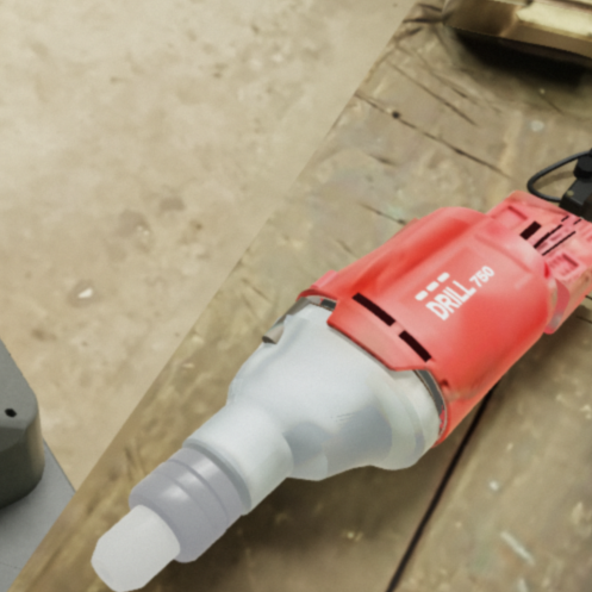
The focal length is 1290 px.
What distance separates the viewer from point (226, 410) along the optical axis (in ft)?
1.791

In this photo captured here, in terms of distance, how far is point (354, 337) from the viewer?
547 millimetres

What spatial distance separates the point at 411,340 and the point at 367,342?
0.76 inches

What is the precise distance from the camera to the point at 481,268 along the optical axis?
1.916 feet

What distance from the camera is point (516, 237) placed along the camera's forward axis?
602 millimetres

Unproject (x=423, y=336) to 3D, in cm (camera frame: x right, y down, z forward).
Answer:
(5.5, 1.7, 55.3)

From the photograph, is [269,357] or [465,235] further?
[465,235]

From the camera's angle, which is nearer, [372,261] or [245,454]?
[245,454]

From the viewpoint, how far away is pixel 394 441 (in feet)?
1.817

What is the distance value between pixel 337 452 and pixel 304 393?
1.12 inches

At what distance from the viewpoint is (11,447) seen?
1123 millimetres

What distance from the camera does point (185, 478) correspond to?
51.9 centimetres

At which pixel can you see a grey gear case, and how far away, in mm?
(323, 407), 541 mm

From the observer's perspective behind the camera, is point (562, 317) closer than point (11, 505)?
Yes

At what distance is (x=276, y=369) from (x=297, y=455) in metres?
0.037

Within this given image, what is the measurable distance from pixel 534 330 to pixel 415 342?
75mm

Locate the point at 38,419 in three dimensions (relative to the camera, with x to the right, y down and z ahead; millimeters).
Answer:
(-230, 111, 1155)

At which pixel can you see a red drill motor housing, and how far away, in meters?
(444, 309), 0.566 meters

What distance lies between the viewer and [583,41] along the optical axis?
756 mm
